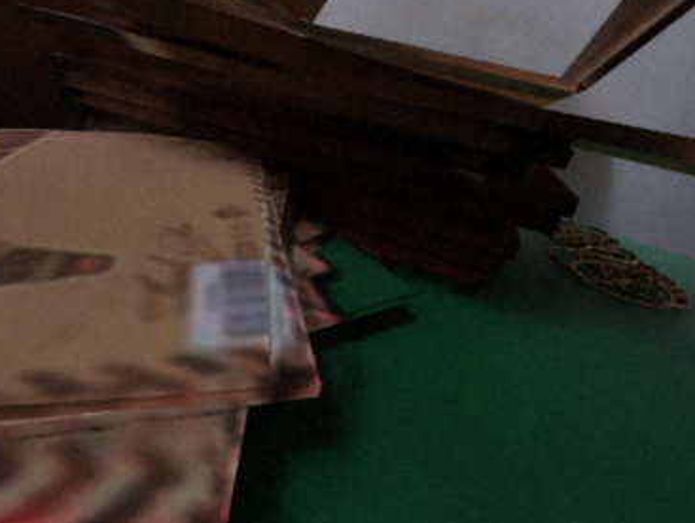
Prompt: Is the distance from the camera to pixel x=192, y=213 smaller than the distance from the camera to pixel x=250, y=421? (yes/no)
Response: no

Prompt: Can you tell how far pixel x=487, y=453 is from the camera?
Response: 95mm

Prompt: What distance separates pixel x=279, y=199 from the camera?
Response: 154mm

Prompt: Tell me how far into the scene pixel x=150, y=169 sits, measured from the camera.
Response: 138mm

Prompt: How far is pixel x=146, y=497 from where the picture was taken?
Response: 50mm

